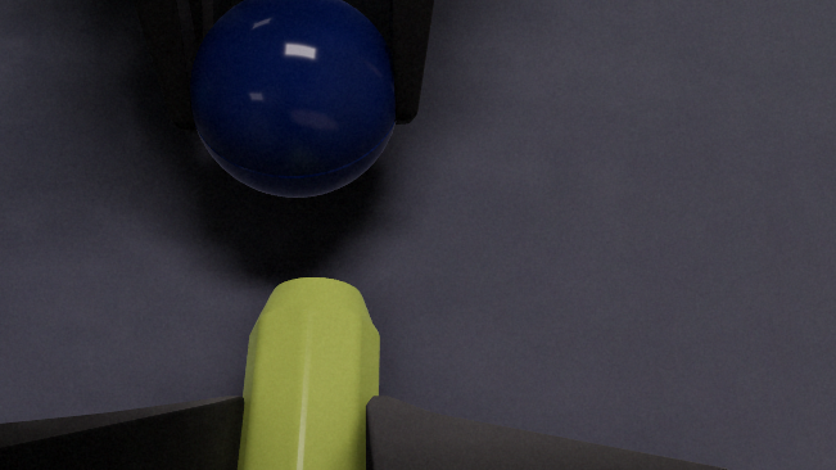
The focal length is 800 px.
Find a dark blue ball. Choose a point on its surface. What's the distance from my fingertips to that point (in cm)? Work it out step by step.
Where the fingertips would meet: at (309, 442), depth ≈ 11.2 cm
Dark blue ball: at (313, 105), depth ≈ 11.7 cm
Ahead = object depth - fingertip depth = 11.7 - 11.2 = 0.5 cm
Right of the fingertips ≈ 0.0 cm
Down from the fingertips ≈ -4.8 cm
Distance = sqrt(ahead^2 + right^2 + down^2) = sqrt(0.5^2 + 0.0^2 + (-4.8)^2) = 4.8 cm
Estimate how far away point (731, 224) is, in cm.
15.4
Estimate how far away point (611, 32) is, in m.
0.182
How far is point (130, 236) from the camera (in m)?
0.153
